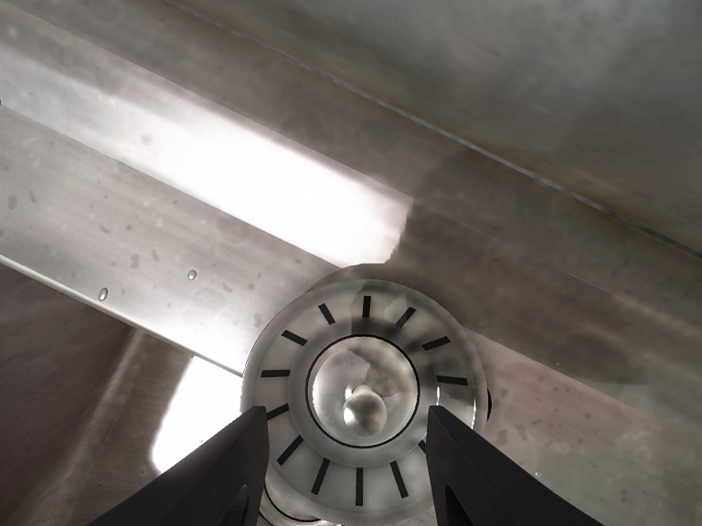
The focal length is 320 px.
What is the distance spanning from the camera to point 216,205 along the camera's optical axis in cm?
11.2

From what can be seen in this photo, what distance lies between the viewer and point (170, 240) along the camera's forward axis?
0.112 meters

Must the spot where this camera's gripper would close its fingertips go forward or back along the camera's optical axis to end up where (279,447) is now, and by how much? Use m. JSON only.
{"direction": "forward", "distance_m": 0.030}

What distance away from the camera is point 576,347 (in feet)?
0.357

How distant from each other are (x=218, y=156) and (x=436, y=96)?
0.072 meters

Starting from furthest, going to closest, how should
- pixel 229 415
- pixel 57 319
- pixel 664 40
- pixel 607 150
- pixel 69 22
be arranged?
pixel 229 415 → pixel 57 319 → pixel 69 22 → pixel 607 150 → pixel 664 40

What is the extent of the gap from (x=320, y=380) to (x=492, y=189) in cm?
8.5

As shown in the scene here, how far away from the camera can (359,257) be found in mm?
110

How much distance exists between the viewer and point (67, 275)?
0.367 feet

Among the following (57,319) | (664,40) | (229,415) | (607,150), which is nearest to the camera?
(664,40)

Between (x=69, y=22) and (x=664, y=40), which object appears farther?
(x=69, y=22)

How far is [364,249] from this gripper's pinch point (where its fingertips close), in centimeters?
5.6

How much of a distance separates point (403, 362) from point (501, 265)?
0.151ft

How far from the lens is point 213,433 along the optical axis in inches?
11.73

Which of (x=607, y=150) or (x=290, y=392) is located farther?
(x=290, y=392)

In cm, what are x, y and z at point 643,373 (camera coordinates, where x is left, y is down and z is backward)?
(-10.0, 3.8, -10.8)

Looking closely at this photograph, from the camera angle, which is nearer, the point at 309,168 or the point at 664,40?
the point at 664,40

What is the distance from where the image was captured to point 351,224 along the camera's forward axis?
10.7 cm

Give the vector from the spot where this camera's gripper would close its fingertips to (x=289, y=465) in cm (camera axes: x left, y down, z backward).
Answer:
(1.9, 2.8, -3.0)

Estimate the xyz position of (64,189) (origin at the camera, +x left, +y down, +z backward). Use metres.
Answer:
(0.101, -0.026, -0.112)

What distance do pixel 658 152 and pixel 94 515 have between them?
454mm

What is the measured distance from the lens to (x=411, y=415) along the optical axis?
109mm

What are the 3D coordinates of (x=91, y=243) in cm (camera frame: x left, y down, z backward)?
(9.2, -0.7, -11.2)

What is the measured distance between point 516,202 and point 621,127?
36 mm

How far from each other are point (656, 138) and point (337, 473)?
125 millimetres

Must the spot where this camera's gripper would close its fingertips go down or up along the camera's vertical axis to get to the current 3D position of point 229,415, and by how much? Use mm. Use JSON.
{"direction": "down", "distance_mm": 106}

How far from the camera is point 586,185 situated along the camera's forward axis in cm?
9.4
